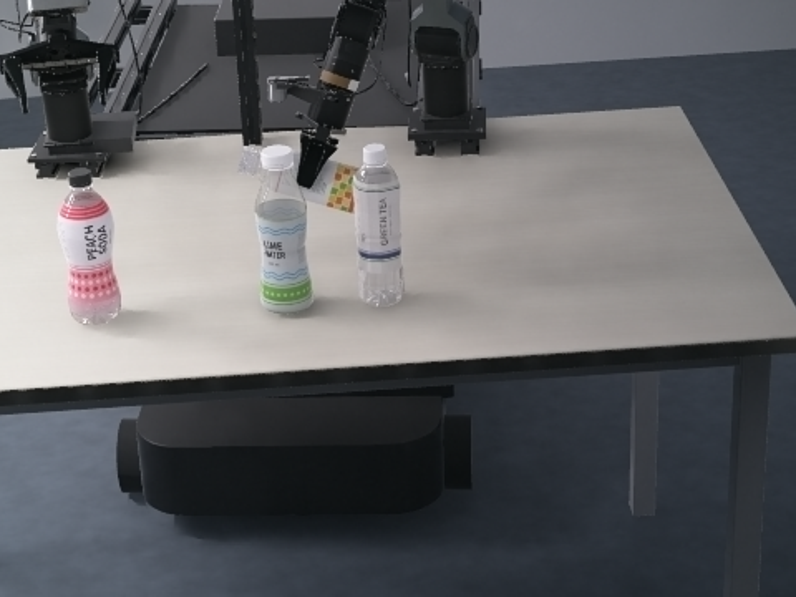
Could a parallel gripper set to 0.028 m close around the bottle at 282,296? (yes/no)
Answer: No.
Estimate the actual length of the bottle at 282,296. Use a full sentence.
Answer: Lengthwise, the bottle at 282,296 comes in at around 0.20 m.
